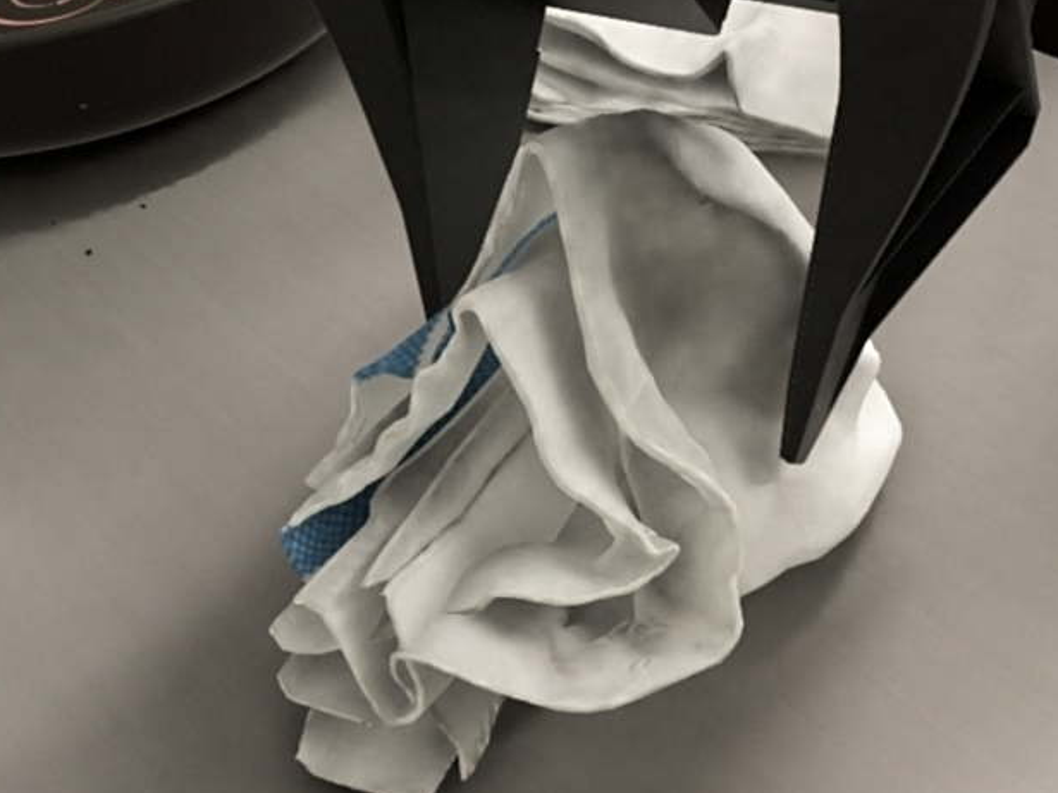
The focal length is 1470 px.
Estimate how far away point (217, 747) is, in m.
0.308
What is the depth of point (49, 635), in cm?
33.7
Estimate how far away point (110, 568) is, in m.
0.351
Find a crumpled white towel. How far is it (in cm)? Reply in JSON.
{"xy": [644, 489], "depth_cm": 25.8}
